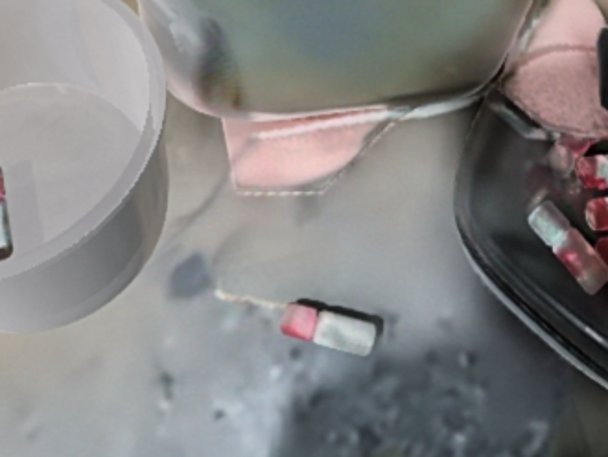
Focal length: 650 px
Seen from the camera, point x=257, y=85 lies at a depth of 16.2 cm.
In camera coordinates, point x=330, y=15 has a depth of 14.4 cm.
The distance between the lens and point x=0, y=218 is 15.6 cm.
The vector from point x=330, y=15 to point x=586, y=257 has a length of 8.4 cm.
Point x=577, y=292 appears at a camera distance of 15.8 cm.
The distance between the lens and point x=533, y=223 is 15.9 cm.
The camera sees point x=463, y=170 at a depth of 16.7 cm.
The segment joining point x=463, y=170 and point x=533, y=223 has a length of 2.3 cm.
